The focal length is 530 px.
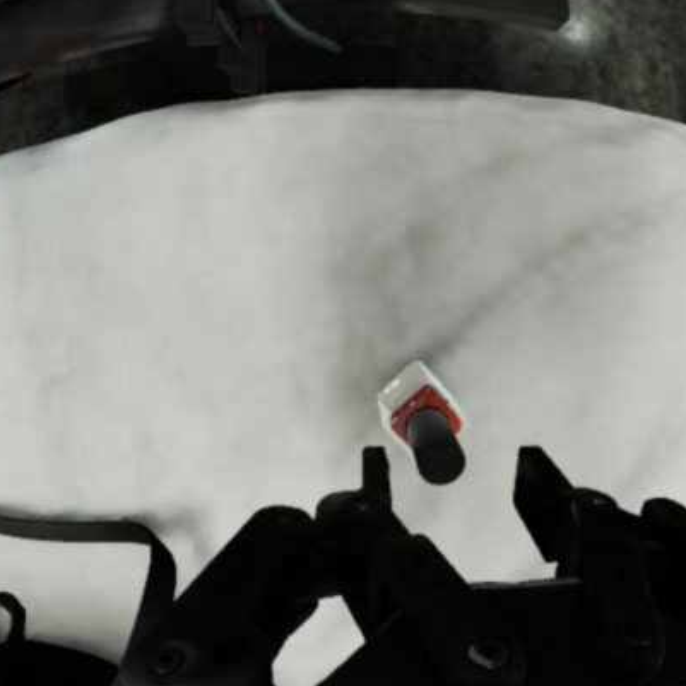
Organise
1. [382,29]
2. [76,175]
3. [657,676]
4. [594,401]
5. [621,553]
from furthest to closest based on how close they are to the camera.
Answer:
[382,29] > [594,401] > [76,175] > [621,553] > [657,676]

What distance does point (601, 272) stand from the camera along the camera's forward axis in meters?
0.240

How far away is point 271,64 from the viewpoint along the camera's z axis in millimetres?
851

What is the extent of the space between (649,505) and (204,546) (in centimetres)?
23.1

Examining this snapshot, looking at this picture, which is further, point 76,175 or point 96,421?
point 96,421

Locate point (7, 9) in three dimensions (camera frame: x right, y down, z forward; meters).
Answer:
(-0.228, -0.250, 0.276)

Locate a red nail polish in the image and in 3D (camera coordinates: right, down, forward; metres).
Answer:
[394,411], at (0.021, 0.027, 0.211)

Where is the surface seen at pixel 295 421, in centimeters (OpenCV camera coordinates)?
(-2.3, 3.8, 25.7)

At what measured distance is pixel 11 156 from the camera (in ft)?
0.722

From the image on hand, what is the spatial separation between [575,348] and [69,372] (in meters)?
0.258

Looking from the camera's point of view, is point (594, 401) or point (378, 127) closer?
point (378, 127)

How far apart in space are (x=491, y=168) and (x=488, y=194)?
0.040 feet

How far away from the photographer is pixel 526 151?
0.229 meters

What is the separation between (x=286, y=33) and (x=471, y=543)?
1010 millimetres

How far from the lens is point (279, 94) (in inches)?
9.06

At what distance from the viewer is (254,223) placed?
0.783 ft

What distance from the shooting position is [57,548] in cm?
27.0

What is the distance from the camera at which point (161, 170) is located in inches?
8.90
